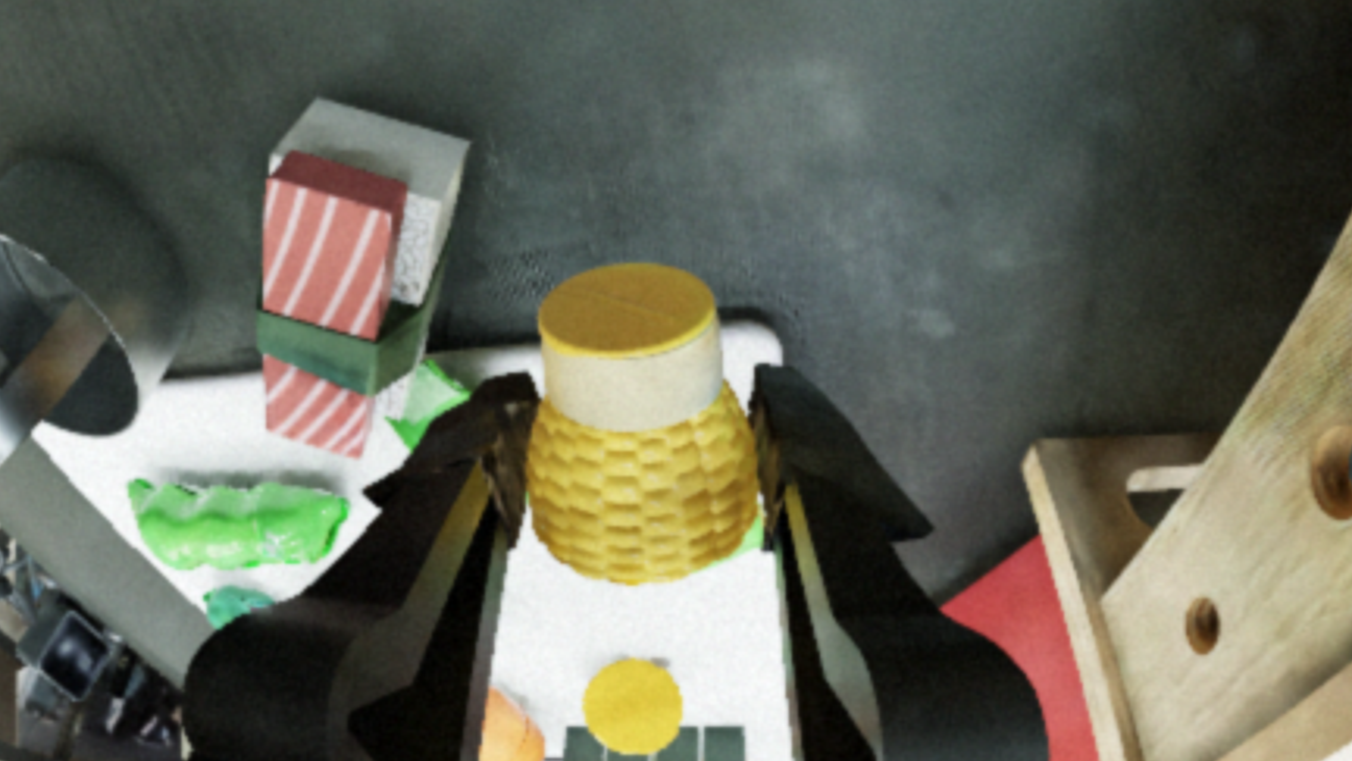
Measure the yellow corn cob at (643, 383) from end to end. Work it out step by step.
Physical size ≈ 5.0 cm
Edges: (643, 263), (643, 585)
Apparent size = 585 - 263 = 322 px
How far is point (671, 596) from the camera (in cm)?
27.0
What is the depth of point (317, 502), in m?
0.213
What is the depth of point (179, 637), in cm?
34.9
